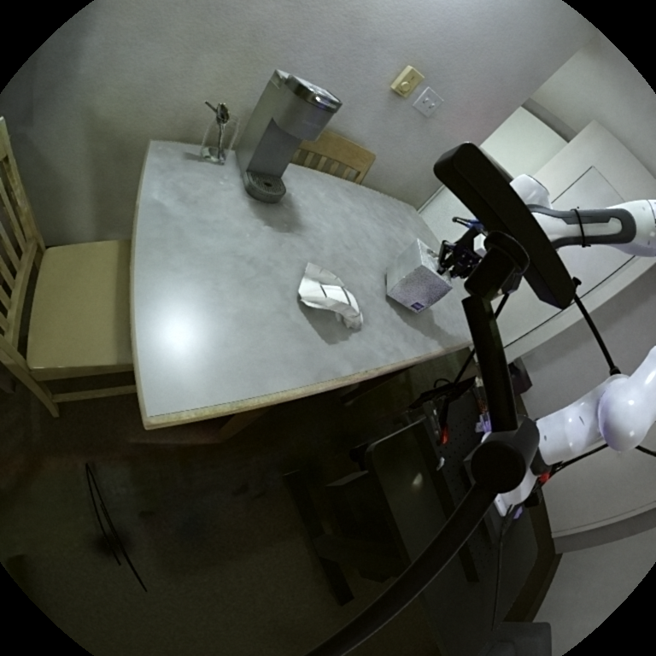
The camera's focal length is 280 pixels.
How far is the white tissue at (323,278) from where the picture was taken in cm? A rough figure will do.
58
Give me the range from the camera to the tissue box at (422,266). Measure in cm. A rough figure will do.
59
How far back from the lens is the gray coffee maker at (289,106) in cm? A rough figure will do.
45
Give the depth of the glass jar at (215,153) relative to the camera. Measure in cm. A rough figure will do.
59
